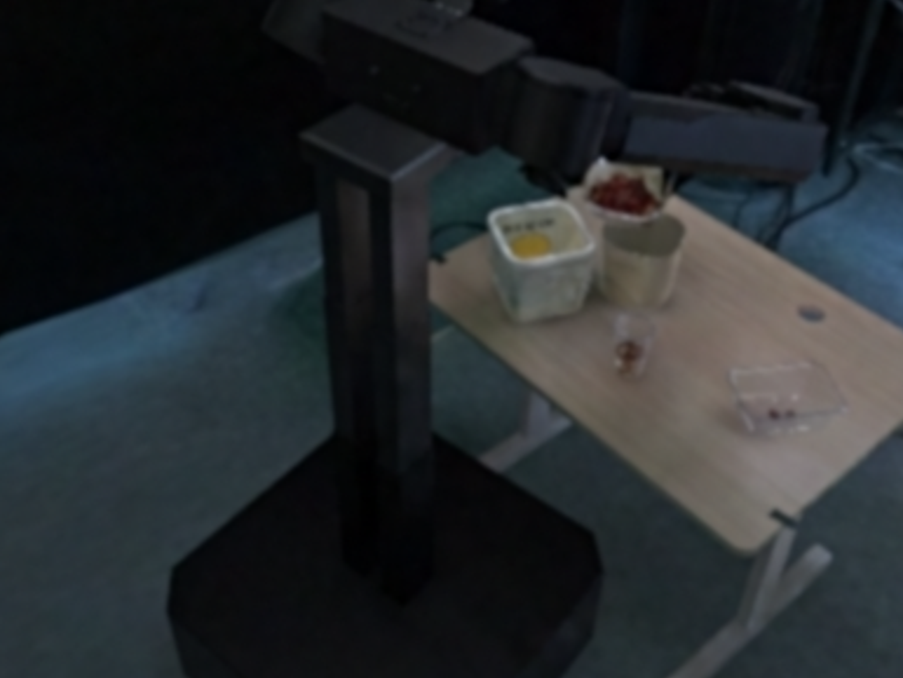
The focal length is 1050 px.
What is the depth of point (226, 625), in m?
1.782
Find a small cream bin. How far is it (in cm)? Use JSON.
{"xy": [629, 261], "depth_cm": 183.5}
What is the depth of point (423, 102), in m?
1.294
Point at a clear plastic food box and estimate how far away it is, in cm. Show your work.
Location: (749, 388)
Edge pixels: (732, 405), (839, 393)
Size in pixels = sqrt((839 - 732)^2 + (405 - 393)^2) = 108 px
Actual size ≈ 17.0 cm
Distance from the camera = focal length * actual size / size in pixels = 1050 * 17.0 / 108 = 165.3 cm
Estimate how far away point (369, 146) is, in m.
1.298
